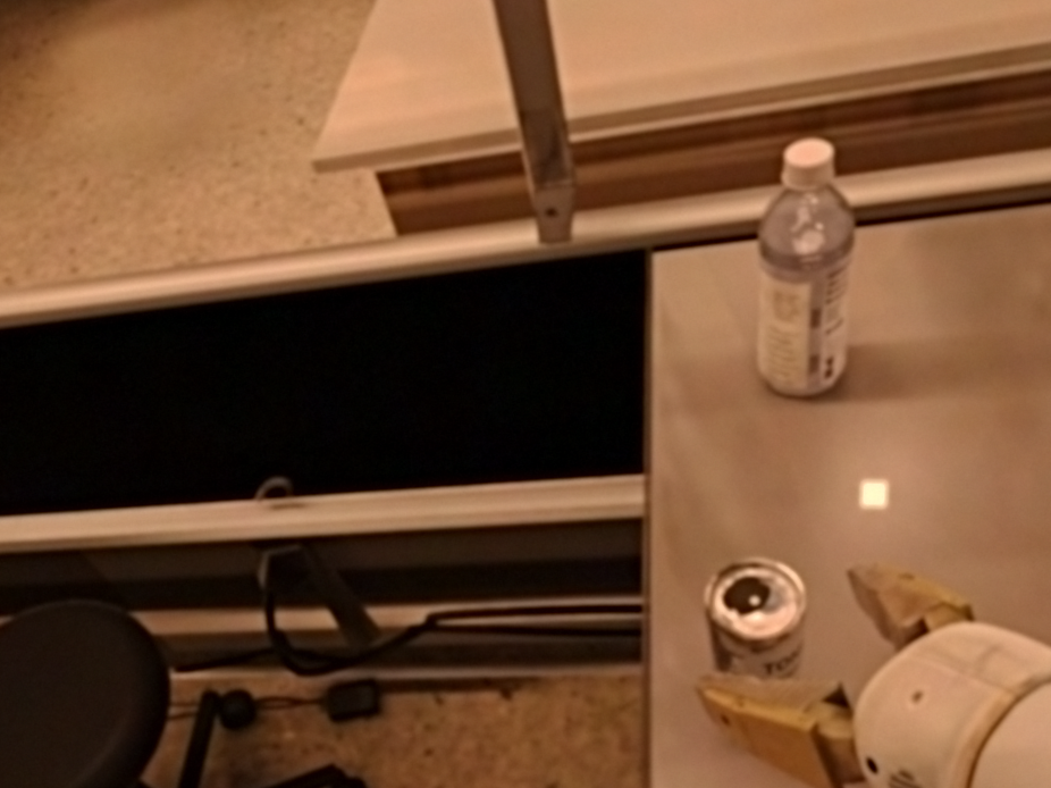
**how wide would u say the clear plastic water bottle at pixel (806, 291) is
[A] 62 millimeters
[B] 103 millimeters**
A

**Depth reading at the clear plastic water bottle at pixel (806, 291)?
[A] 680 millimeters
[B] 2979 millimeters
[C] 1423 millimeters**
A

